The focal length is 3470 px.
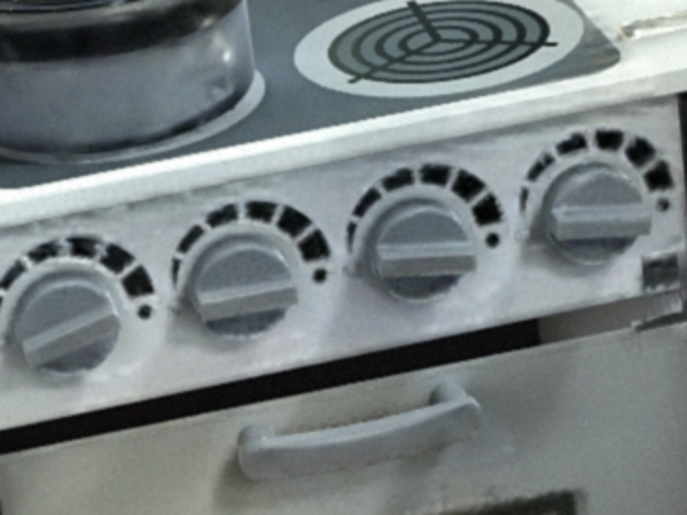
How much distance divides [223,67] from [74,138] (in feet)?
0.212

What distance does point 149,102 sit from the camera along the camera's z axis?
4.344 feet

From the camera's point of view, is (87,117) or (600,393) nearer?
(87,117)

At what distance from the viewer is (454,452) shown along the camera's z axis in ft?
4.613

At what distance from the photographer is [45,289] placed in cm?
132.1

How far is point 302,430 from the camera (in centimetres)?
138.8

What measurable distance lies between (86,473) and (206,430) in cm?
5.1

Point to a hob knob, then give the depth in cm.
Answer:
(82, 323), 132.1 cm

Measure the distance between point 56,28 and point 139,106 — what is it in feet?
0.149

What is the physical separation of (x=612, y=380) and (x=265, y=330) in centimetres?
15.3

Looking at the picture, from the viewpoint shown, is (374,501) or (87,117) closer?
(87,117)

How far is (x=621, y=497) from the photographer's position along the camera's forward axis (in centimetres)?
143.0

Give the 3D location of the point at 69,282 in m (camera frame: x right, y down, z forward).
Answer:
(-0.105, 0.010, 1.322)

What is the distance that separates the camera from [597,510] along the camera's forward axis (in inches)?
56.31

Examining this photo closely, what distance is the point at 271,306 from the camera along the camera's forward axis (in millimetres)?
1334

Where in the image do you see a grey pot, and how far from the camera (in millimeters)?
(180,82), 1328 millimeters

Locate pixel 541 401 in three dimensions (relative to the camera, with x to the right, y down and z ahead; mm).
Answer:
(80, 58, 1405)

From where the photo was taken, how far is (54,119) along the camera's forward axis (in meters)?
1.325
